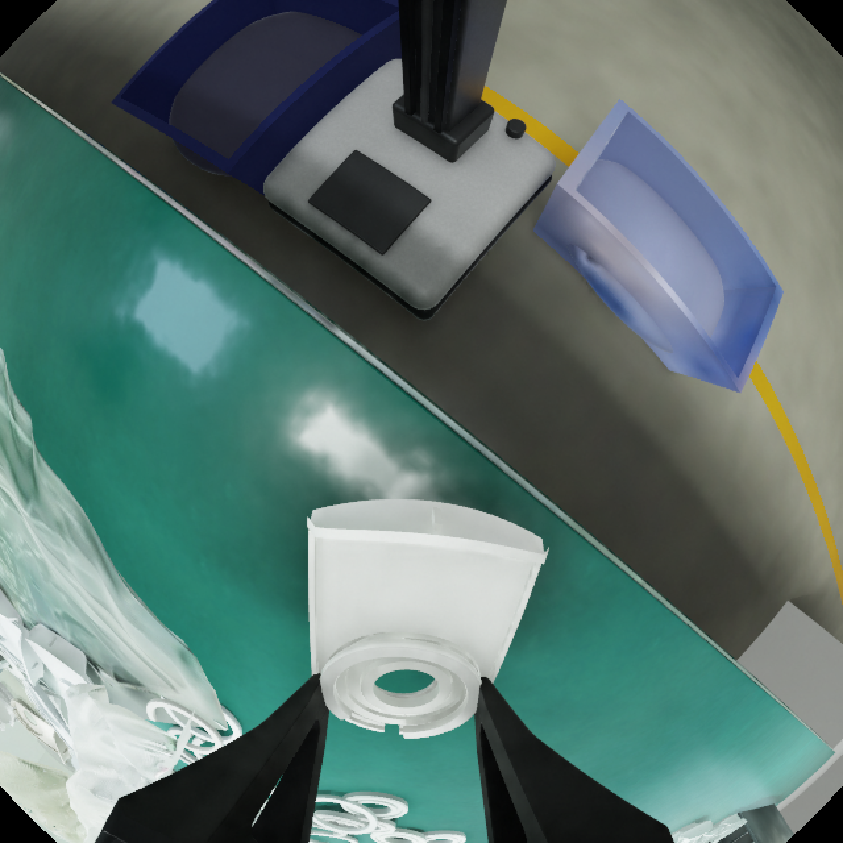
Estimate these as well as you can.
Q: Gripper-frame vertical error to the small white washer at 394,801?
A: 14.6 cm down.
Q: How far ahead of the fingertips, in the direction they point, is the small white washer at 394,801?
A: About 2.0 cm.
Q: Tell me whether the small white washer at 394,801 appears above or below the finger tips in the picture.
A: Below.
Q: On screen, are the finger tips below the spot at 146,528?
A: Yes.
